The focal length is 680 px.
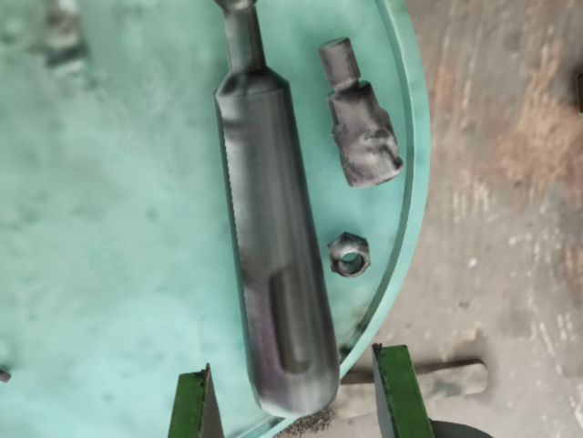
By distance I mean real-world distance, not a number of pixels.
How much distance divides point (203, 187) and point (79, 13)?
4.7 centimetres

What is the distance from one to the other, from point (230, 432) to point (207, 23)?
111 millimetres

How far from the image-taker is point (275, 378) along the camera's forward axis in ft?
0.535

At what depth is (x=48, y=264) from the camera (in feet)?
0.556

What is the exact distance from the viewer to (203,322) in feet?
0.585

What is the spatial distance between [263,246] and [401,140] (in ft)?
0.140

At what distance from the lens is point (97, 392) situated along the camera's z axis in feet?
0.605

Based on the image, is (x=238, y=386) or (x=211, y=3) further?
(x=238, y=386)

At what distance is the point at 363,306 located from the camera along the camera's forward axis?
18.0 cm

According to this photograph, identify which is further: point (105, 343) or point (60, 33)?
point (105, 343)

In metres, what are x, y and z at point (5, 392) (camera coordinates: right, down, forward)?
(-0.077, 0.046, 0.183)

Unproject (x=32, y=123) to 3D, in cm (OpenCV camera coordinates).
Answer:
(-5.9, -2.2, 15.6)

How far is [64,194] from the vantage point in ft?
0.534

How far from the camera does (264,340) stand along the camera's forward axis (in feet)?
0.526

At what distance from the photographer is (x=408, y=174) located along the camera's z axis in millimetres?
166

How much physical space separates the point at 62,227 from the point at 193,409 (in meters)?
0.057
